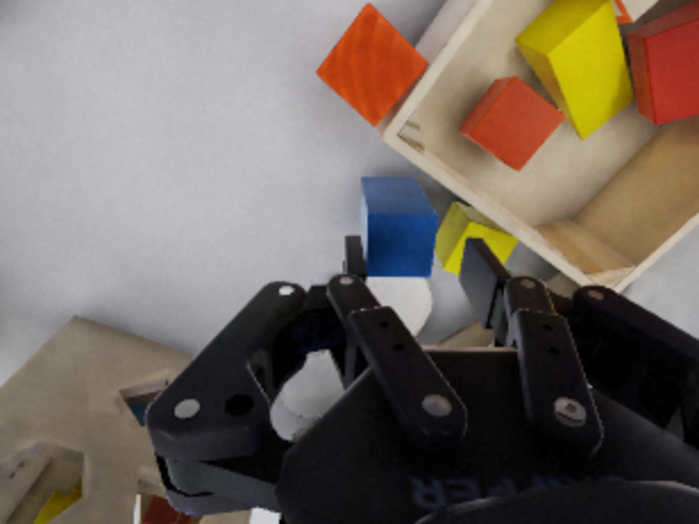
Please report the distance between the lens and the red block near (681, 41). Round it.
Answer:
Roughly 7 in.
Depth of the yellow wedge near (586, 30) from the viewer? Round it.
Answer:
Roughly 7 in.
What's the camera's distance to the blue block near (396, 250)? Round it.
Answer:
Roughly 7 in.
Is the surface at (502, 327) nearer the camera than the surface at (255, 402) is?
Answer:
No.
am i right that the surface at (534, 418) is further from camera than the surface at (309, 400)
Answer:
No.
